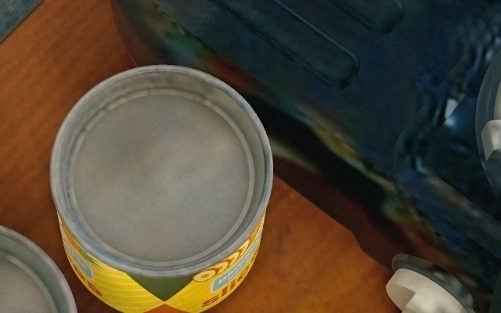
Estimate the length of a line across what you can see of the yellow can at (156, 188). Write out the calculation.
True span ≈ 6.5 cm
Edge pixels: (51, 188), (271, 188)
Apparent span = 271 - 51 = 220 px
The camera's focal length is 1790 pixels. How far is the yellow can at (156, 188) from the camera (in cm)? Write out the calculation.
Depth = focal length * true span / apparent span = 1790 * 6.5 / 220 = 52.9 cm
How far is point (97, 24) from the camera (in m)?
0.604
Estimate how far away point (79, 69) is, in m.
0.598
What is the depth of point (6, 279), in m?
0.496
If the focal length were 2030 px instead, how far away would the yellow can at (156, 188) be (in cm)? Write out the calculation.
Depth = focal length * true span / apparent span = 2030 * 6.5 / 220 = 60.0 cm
